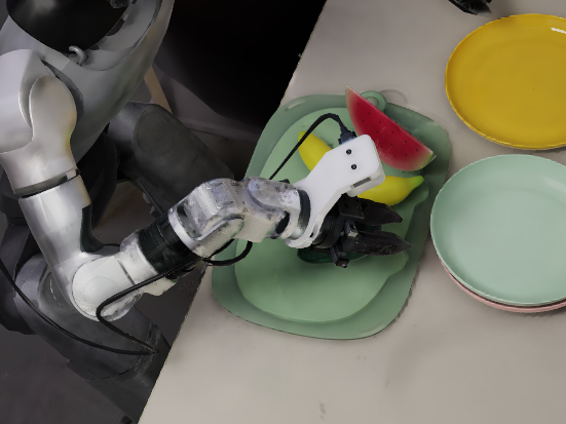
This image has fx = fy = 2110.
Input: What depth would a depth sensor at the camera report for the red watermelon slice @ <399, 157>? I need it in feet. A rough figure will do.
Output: Around 8 ft
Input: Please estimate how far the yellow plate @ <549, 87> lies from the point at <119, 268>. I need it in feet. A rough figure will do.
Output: Around 2 ft
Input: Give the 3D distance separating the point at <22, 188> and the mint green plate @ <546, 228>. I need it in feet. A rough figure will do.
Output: Around 2 ft
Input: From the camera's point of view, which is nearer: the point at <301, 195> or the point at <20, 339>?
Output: The point at <301, 195>
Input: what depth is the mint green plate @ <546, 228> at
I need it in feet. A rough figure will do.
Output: Around 7 ft
